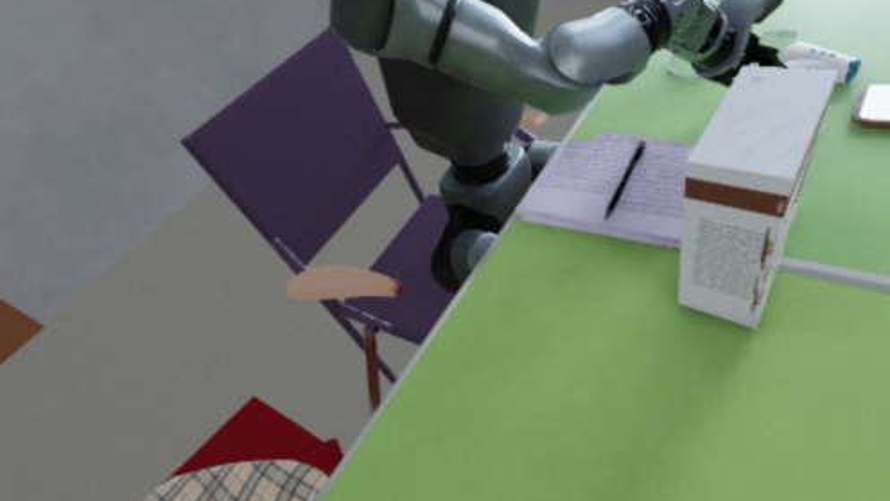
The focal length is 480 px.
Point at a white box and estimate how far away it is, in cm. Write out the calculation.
Pixel: (727, 261)
Opposite edges: (703, 311), (776, 68)
Size in pixels = √((776 - 703)² + (311 - 68)²) = 254 px
Real size ≈ 21.9 cm
Depth = focal length × real size / size in pixels = 480 × 21.9 / 254 = 41.4 cm
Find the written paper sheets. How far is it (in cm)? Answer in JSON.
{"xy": [587, 196], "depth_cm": 62.1}
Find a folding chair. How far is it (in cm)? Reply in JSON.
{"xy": [296, 169], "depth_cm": 98.4}
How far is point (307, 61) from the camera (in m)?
0.964
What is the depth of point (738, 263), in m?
0.399
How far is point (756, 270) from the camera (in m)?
0.393
